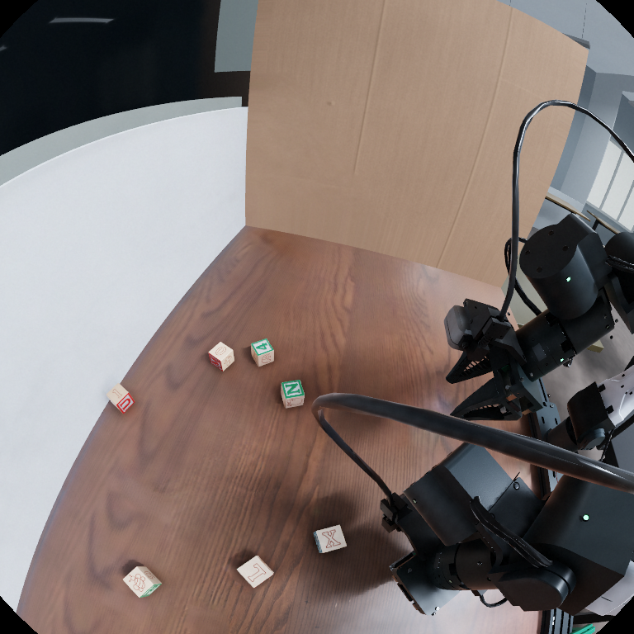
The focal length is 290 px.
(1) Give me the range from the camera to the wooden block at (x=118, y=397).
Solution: about 35.8 centimetres
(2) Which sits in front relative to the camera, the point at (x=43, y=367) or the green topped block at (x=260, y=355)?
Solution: the point at (x=43, y=367)
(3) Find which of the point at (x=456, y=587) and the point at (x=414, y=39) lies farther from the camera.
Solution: the point at (x=414, y=39)
